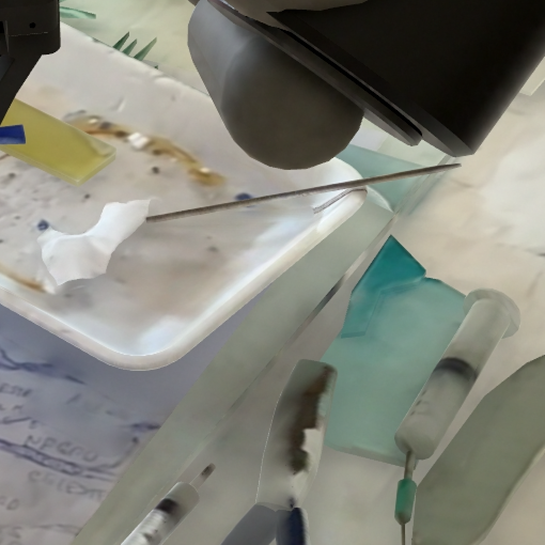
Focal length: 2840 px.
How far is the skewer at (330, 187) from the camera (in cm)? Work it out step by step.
Real size ≈ 12.8 cm
Edges: (146, 220), (461, 164)
Size in the image = √((461 − 146)² + (220 − 164)²) = 320 px
Distance from the camera = focal length × real size / size in the image = 2840 × 12.8 / 320 = 113.6 cm
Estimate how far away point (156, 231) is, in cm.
114.6
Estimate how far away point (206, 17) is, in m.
0.743
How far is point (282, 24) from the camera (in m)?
0.654
